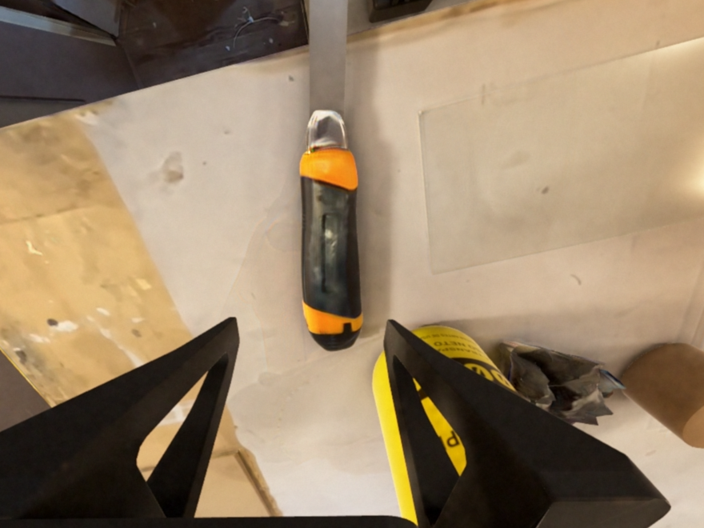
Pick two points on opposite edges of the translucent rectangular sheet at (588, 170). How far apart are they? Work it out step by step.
Physical size: about 11.6 cm
Edge pixels: (568, 72), (603, 239)
Size in the image = sqrt((603 - 568)^2 + (239 - 72)^2) = 171 px
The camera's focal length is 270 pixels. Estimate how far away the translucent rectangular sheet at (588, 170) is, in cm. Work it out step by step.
Depth = focal length * physical size / size in the image = 270 * 11.6 / 171 = 18.3 cm
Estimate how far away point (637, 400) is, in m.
0.24
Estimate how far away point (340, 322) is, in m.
0.20
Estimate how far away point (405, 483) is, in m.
0.15
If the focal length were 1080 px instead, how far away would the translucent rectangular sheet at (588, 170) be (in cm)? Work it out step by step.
Depth = focal length * physical size / size in the image = 1080 * 11.6 / 171 = 73.3 cm
